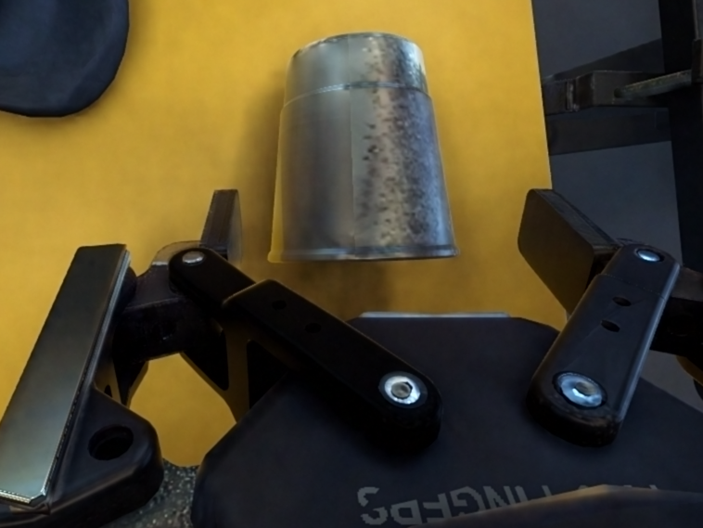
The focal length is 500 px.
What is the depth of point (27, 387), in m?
0.07
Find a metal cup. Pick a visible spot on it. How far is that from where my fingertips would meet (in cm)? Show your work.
Where the fingertips would meet: pixel (375, 197), depth ≈ 17.0 cm
Metal cup: pixel (339, 120), depth ≈ 15.1 cm
Ahead = object depth - fingertip depth = 15.1 - 17.0 = -1.9 cm
Right of the fingertips ≈ -1.4 cm
Down from the fingertips ≈ -2.3 cm
Straight-line distance = √(ahead² + right² + down²) = √((-1.9)² + (-1.4)² + (-2.3)²) = 3.3 cm
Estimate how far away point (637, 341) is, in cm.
8.1
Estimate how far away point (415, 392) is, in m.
0.07
